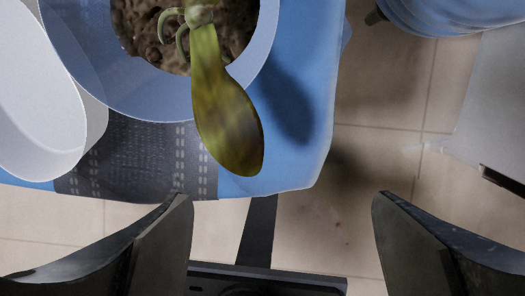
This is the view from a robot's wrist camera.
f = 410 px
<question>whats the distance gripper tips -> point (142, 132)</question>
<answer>29.1cm</answer>
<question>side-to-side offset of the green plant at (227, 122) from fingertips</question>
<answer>3.1cm to the left</answer>
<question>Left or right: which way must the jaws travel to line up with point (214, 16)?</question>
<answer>Left</answer>
